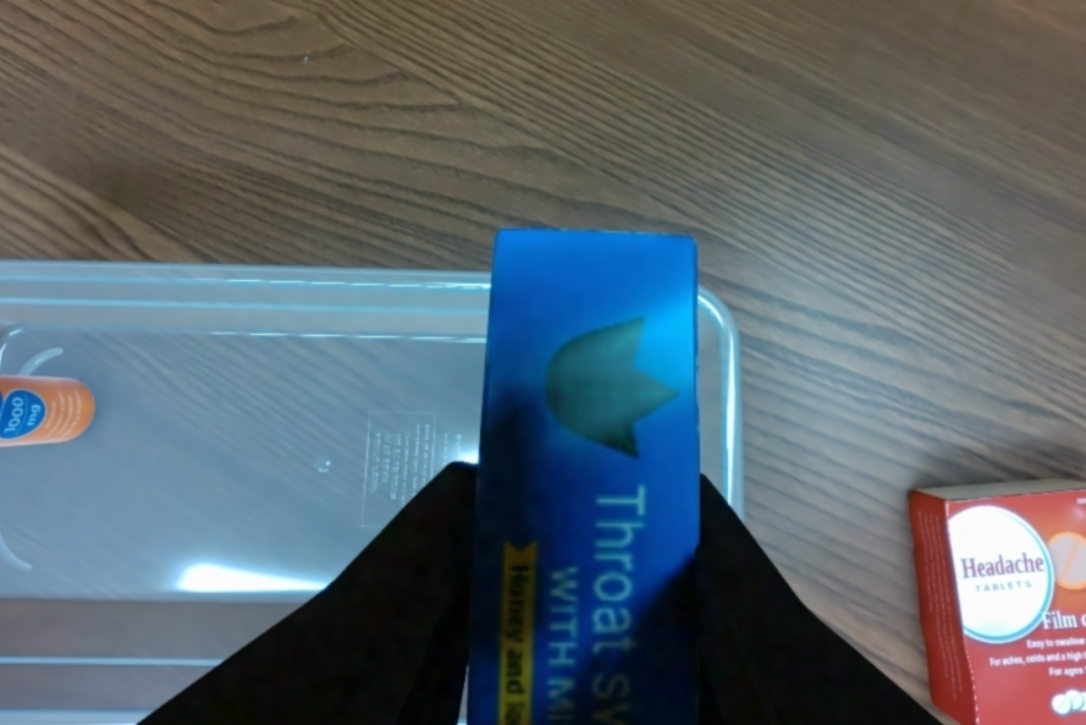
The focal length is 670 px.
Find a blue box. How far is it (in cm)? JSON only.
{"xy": [629, 456], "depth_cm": 7.7}
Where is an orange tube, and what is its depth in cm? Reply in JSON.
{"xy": [33, 402], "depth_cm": 25.6}
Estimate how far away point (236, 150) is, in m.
0.31
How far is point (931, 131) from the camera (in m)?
0.32
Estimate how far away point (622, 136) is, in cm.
31.9
